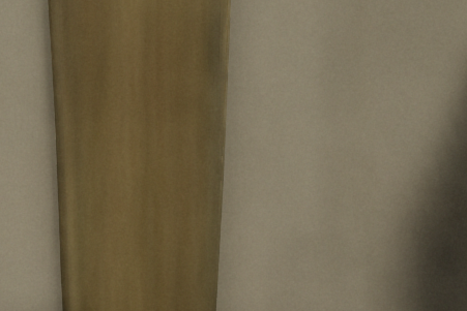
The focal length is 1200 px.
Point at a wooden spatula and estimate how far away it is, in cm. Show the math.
Pixel: (161, 44)
Endpoints: (57, 182), (223, 182)
Span in the image = 223 - 57 = 166 px
Physical span ~ 2.4 cm
Distance = focal length * physical span / span in the image = 1200 * 2.4 / 166 = 17.3 cm
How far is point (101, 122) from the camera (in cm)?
17.0
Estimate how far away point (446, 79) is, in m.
0.208
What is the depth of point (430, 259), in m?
0.214
